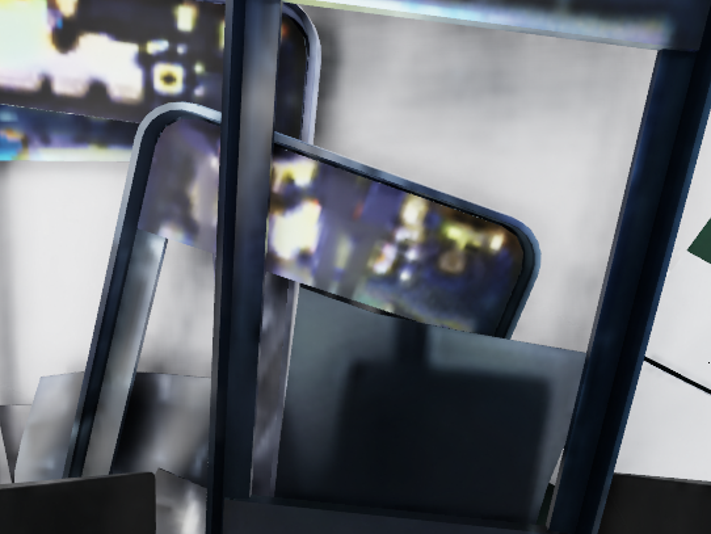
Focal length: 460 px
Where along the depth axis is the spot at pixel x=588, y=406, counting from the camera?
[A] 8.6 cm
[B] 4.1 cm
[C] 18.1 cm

[A]

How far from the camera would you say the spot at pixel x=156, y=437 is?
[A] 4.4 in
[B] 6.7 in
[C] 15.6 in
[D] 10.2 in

[A]

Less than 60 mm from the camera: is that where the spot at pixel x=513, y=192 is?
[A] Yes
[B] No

[B]

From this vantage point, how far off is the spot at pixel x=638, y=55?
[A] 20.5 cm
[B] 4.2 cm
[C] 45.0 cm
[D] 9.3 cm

[D]

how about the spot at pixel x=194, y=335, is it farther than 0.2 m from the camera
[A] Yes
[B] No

[B]

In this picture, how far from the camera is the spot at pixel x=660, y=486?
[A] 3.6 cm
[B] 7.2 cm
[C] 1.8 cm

[B]

